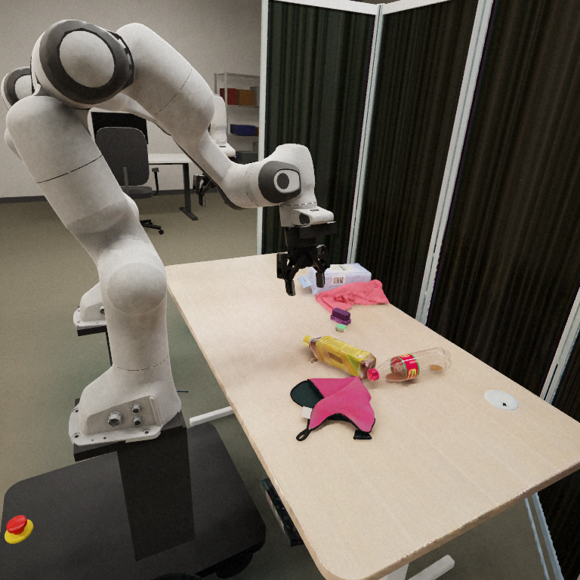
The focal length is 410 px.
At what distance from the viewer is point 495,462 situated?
0.811 meters

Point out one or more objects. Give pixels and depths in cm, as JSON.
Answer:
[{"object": "red cloth", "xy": [347, 299], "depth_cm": 143.3}, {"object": "yellow drink bottle", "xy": [360, 359], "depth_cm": 102.8}, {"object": "clear bottle", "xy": [416, 368], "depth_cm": 102.3}]

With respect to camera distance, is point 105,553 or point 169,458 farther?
point 105,553

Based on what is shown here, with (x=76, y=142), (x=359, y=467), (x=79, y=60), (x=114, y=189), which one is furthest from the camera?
(x=359, y=467)

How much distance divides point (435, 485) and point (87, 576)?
98.8 centimetres

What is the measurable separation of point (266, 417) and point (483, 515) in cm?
45.0

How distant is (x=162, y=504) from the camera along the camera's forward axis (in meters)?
0.924

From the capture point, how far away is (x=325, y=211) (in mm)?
897

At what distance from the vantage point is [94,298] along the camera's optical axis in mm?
1202

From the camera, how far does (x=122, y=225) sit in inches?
28.75

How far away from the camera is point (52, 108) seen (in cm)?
58.7

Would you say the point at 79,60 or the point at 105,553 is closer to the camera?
the point at 79,60

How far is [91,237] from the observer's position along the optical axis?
2.342ft

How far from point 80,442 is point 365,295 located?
995mm

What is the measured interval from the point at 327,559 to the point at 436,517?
0.209 m

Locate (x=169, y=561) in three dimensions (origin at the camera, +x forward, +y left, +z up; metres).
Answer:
(1.152, 0.342, -0.772)

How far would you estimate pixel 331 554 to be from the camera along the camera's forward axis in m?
0.628

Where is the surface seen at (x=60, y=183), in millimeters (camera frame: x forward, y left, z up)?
(613, 348, 162)
